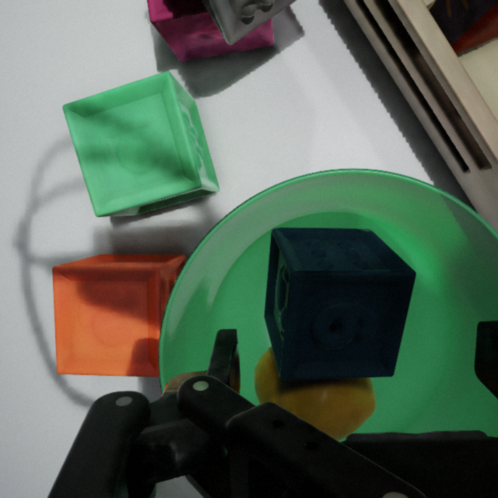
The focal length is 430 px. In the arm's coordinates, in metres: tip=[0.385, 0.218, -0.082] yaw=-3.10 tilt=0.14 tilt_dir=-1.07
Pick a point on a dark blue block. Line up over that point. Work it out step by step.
Dark blue block: at (355, 315)
Going straight down, the gripper lands at: (343, 321)
Error right in the image ≈ 0.005 m
Error up in the image ≈ 0.003 m
Image right, in the arm's axes = (cos(yaw), sin(yaw)) = (cos(-3.10), sin(-3.10)) = (-0.999, -0.042)
Image up, in the arm's axes = (-sin(yaw), cos(yaw)) = (0.042, -0.999)
Move = error right × image right + error up × image up = 0.005 × (-0.999, -0.042) + 0.003 × (0.042, -0.999) = (-0.005, -0.003) m
Target = tip + move = (0.385, 0.218) + (-0.005, -0.003) = (0.380, 0.215) m
Length of the move = √((-0.005)² + (-0.003)²) = 0.006 m
Lined up before the move (within 0.02 m)? 0.006 < 0.02, so yes
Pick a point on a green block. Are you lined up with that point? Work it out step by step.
Green block: at (155, 140)
Going straight down, the gripper lands at: (343, 321)
Error right in the image ≈ -0.084 m
Error up in the image ≈ 0.084 m
Image right, in the arm's axes = (cos(yaw), sin(yaw)) = (cos(-3.10), sin(-3.10)) = (-0.999, -0.042)
Image up, in the arm's axes = (-sin(yaw), cos(yaw)) = (0.042, -0.999)
Move = error right × image right + error up × image up = -0.084 × (-0.999, -0.042) + 0.084 × (0.042, -0.999) = (0.087, -0.080) m
Target = tip + move = (0.385, 0.218) + (0.087, -0.080) = (0.472, 0.138) m
Length of the move = √(0.087² + (-0.080)²) = 0.118 m
Lined up (within 0.02 m)? 0.118 ≥ 0.02, so no
